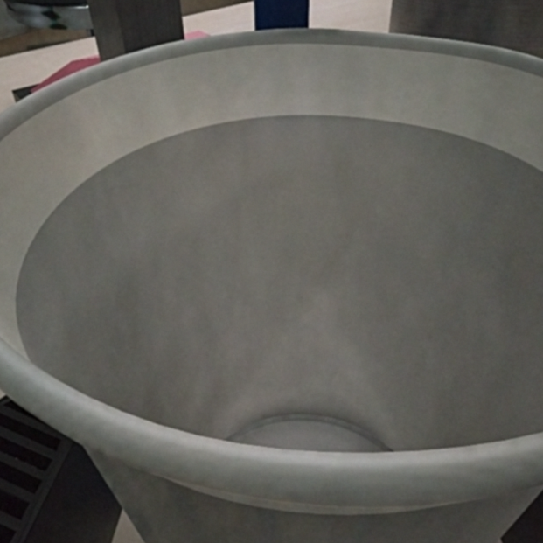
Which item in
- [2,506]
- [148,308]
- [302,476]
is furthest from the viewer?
[148,308]

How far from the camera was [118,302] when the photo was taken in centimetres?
8.4

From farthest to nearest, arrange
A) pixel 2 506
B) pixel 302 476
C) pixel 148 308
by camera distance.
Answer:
pixel 148 308 > pixel 2 506 > pixel 302 476

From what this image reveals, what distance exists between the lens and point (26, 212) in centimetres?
6.2

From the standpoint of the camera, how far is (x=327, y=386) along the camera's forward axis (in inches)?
4.83

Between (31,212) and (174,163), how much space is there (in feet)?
0.090

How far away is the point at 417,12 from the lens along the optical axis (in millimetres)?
293

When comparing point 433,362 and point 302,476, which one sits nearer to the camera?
point 302,476

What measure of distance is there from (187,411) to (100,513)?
0.030m

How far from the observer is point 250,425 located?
0.418 ft

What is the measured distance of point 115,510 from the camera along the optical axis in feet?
0.297

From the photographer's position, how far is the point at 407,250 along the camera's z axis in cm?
9.6

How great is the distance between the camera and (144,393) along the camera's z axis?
0.311ft

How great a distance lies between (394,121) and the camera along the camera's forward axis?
8.5cm

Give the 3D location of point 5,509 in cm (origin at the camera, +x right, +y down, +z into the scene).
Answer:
(-3.4, 3.0, 6.8)

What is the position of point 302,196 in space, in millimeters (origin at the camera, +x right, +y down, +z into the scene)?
(5, -13, 96)

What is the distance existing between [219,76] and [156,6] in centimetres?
12.3

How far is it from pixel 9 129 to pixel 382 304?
2.80 inches

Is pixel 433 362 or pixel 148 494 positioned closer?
pixel 148 494

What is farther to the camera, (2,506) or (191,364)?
(191,364)

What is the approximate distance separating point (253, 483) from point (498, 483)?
1.2 cm

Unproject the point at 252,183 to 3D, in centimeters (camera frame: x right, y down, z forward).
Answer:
(-0.3, -1.5, 9.3)
